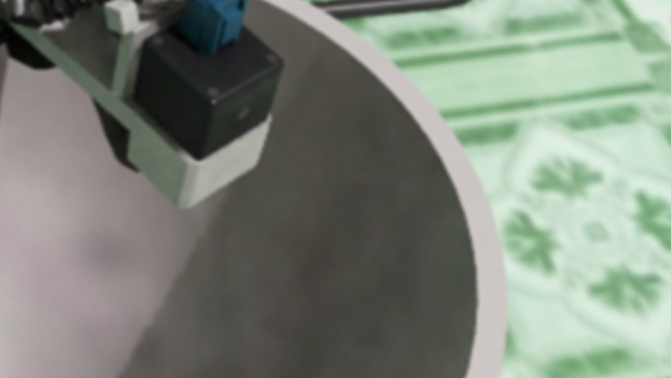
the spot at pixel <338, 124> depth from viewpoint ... 501 mm
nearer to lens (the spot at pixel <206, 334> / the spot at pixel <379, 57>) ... The spot at pixel <379, 57>
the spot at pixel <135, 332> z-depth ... 664 mm
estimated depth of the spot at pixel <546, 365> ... 784 mm
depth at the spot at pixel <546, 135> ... 918 mm
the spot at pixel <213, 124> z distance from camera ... 325 mm
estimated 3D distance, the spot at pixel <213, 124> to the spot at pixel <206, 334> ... 334 mm
